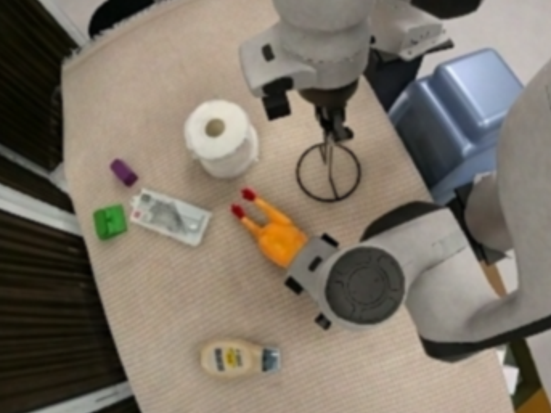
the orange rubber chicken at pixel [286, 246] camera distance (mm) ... 617
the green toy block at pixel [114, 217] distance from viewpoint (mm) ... 729
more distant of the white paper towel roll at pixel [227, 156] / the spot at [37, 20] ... spot at [37, 20]
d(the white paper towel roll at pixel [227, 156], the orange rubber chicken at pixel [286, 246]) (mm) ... 196
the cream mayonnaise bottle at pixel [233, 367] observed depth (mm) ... 589
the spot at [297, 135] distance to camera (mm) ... 737
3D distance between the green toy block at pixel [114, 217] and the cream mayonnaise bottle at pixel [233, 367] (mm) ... 409
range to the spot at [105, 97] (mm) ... 848
